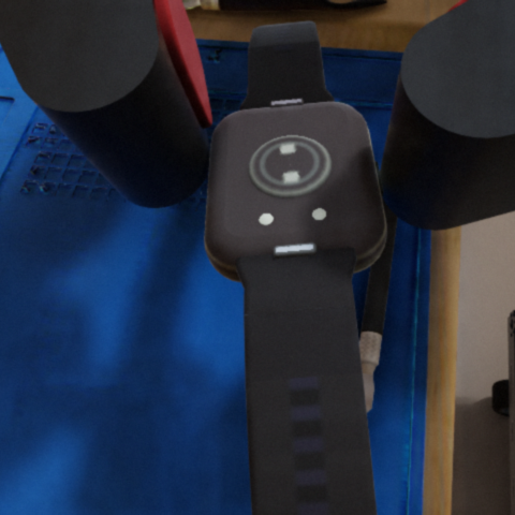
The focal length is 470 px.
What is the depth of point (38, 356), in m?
0.172
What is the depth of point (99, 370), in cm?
16.9
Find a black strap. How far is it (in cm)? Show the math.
Location: (293, 428)
Edge pixels: (245, 384), (362, 377)
Size in pixels = √((362 − 245)² + (384 − 377)²) = 117 px
True size ≈ 2.0 cm
Depth = focal length × true size ÷ size in pixels = 470 × 2.0 ÷ 117 = 8.0 cm
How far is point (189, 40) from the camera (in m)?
0.107
